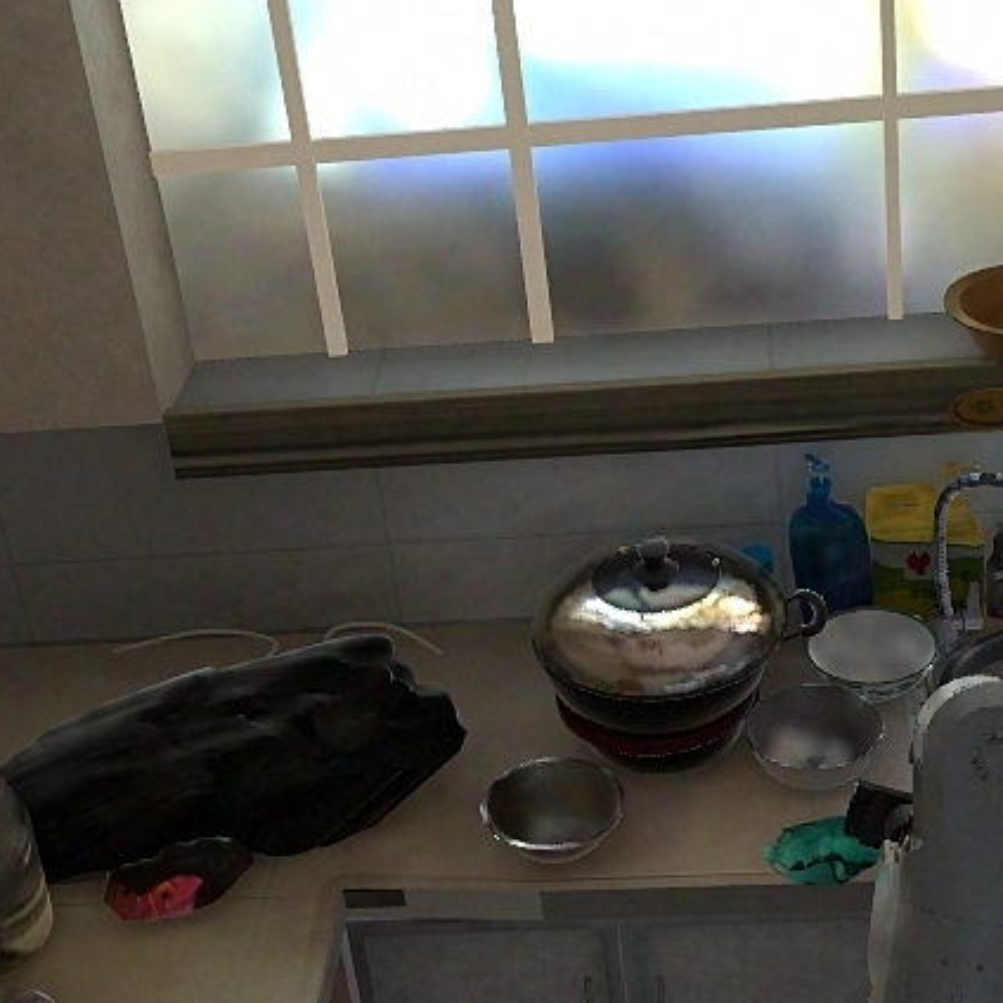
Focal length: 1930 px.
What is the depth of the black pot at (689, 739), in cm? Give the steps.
True size ≈ 25.5 cm
Edges: (556, 703), (742, 722)
Size in pixels = √((742 − 556)² + (722 − 703)²) = 187 px
Distance = focal length × true size / size in pixels = 1930 × 25.5 / 187 = 263.2 cm
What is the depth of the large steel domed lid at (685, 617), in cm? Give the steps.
True size ≈ 33.7 cm
Edges: (534, 617), (787, 617)
Size in pixels = 787 − 534 = 253 px
Distance = focal length × true size / size in pixels = 1930 × 33.7 / 253 = 257.1 cm
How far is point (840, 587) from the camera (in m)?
2.792
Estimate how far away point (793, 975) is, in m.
2.480
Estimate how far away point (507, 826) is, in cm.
250.7
